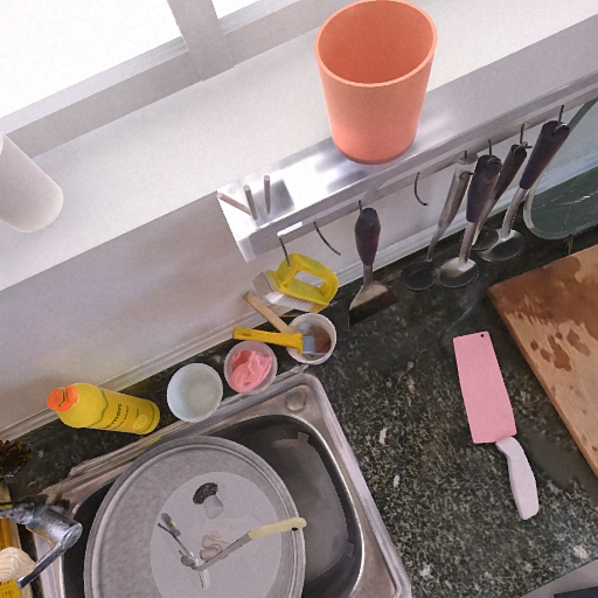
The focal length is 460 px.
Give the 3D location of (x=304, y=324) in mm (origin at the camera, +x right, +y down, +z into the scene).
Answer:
(9, 43, 786)

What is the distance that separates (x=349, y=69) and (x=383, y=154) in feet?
0.287

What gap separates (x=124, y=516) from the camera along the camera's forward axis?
0.777 metres

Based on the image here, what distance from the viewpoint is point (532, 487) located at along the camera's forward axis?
0.669m

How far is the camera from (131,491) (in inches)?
30.44

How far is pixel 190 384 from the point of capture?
80.2 centimetres

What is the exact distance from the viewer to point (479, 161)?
50.2 cm

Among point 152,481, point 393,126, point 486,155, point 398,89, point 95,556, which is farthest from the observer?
point 152,481

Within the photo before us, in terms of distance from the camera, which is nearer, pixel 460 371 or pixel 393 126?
pixel 393 126

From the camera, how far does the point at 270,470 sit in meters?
0.724

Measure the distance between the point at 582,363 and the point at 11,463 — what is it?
0.837 meters

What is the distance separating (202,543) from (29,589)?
267mm

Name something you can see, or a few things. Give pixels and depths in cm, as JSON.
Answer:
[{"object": "pink knife", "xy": [499, 418], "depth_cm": 71.9}, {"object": "yellow handled brush", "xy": [301, 348], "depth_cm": 74.7}, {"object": "tap", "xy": [58, 505], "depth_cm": 74.8}, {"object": "orange cup", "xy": [373, 65], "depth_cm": 43.6}, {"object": "hanging ladle", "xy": [549, 144], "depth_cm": 50.8}, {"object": "hanging utensil", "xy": [460, 182], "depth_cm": 50.4}]

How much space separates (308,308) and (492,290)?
0.365 meters

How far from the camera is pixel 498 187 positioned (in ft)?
1.831

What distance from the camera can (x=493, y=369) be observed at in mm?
746

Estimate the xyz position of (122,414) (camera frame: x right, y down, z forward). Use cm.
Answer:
(-26.1, 17.0, 67.6)

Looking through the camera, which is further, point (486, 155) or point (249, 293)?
point (249, 293)
